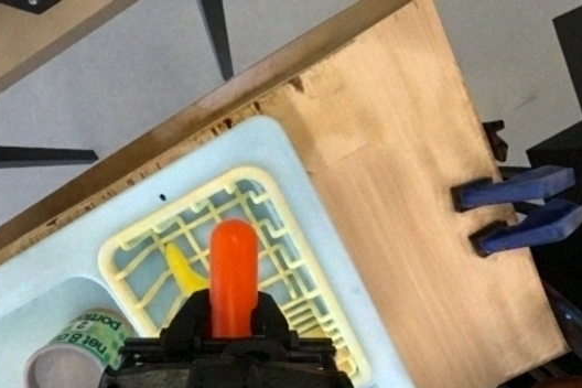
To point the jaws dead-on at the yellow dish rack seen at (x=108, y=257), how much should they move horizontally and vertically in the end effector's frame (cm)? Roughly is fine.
8 to the left, 2 up
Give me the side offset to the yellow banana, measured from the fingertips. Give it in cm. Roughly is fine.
3 to the left
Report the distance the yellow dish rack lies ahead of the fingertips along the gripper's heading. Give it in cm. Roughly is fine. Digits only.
2
